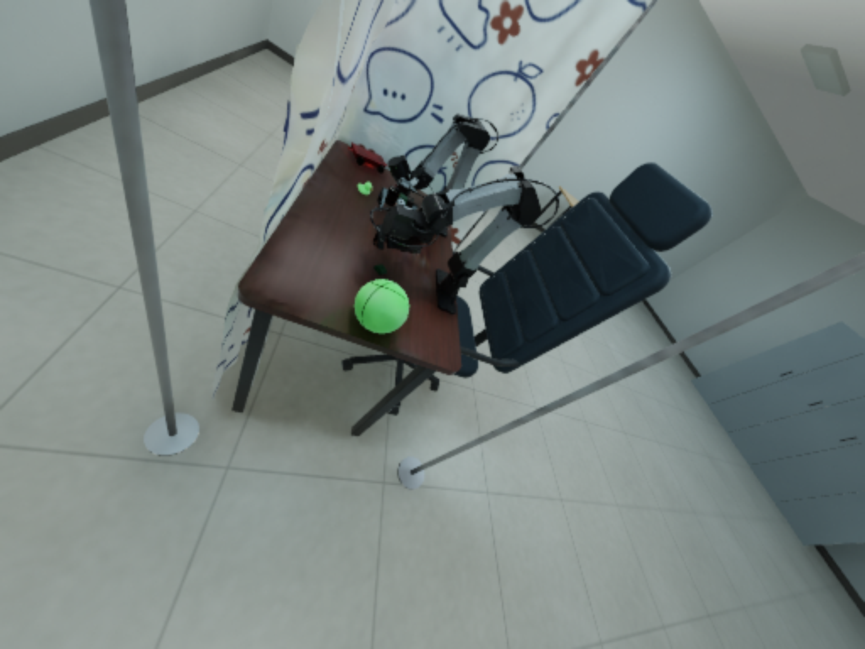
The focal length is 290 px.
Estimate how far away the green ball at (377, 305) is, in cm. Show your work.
Physical size: about 12.6 cm
Opposite edges: (354, 305), (408, 305)
Size in the image = 408 - 354 = 54 px
Depth = focal length * physical size / size in the image = 290 * 12.6 / 54 = 67.7 cm
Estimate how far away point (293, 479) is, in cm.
109.3
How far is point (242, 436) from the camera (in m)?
1.082
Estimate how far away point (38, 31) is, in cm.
113.4
